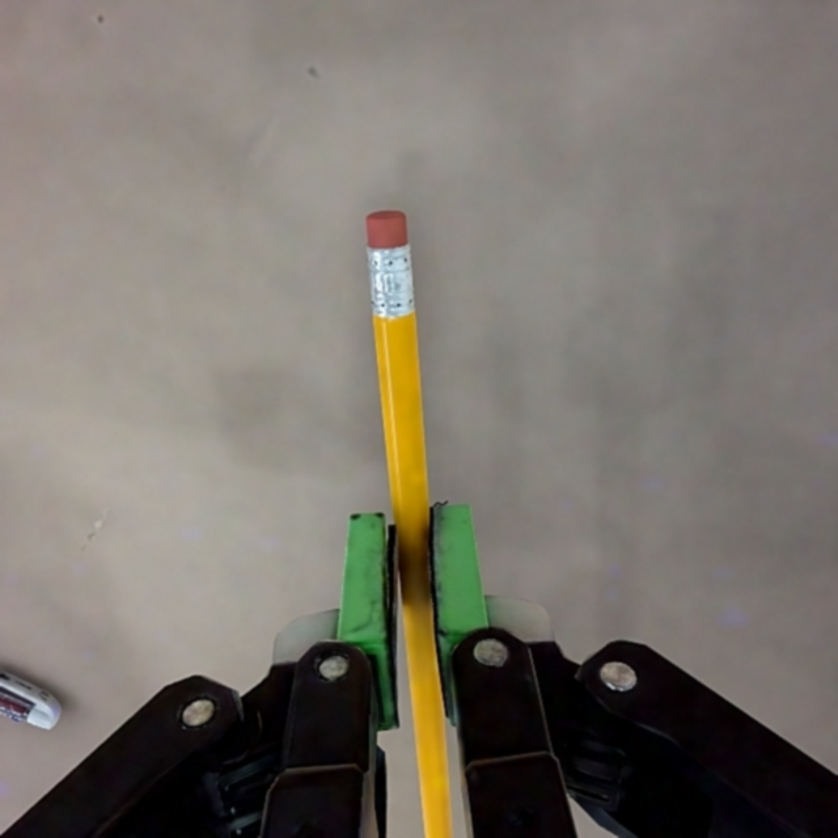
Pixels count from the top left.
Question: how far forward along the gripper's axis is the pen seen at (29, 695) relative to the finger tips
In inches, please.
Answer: 2.6 inches

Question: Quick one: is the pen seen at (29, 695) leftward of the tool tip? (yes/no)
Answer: yes

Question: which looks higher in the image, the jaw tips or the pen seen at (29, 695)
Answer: the jaw tips

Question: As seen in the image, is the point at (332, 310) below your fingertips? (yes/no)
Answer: no

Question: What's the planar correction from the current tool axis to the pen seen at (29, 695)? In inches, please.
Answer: left: 5.3 inches and down: 4.3 inches

